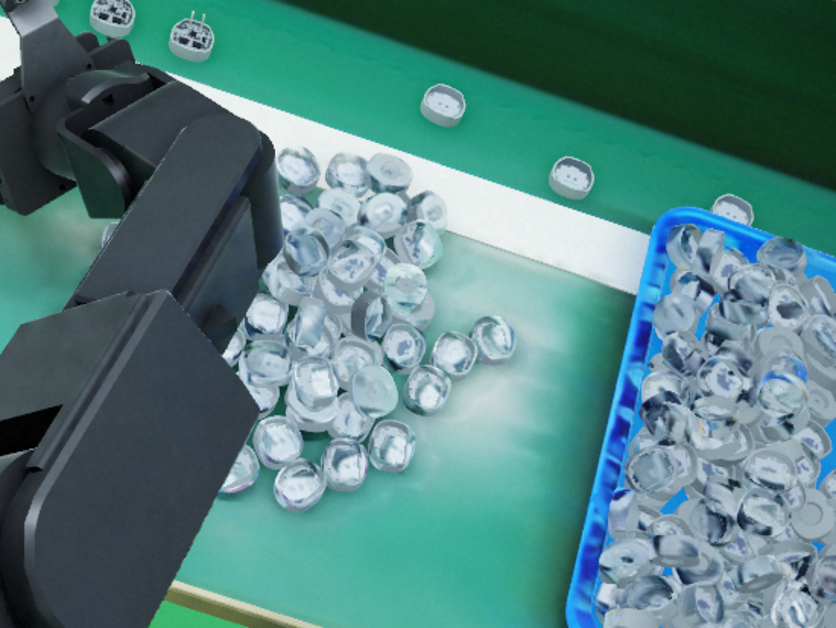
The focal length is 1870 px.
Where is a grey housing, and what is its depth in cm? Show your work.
Pixel: (408, 356)
Endpoints: (383, 339), (422, 358)
Span in pixels = √((422 - 383)² + (358 - 339)²) = 43 px
Real span ≈ 2.7 cm
Distance = focal length · real span / span in pixels = 1870 · 2.7 / 43 = 117.4 cm
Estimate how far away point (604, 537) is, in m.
1.107
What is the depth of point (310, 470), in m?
1.112
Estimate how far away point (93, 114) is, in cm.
100.3
